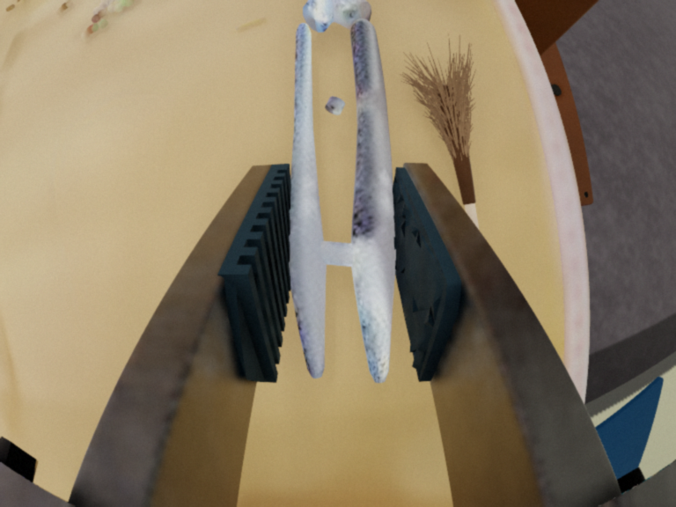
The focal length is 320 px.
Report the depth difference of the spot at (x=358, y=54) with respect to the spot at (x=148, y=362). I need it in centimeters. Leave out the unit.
4.7
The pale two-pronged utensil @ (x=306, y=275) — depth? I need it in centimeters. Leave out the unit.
7.0
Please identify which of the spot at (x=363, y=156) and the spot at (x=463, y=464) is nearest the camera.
spot at (x=463, y=464)
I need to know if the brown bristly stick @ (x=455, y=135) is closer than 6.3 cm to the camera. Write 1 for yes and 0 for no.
0
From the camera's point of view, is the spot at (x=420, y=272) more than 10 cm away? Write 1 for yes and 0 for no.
0
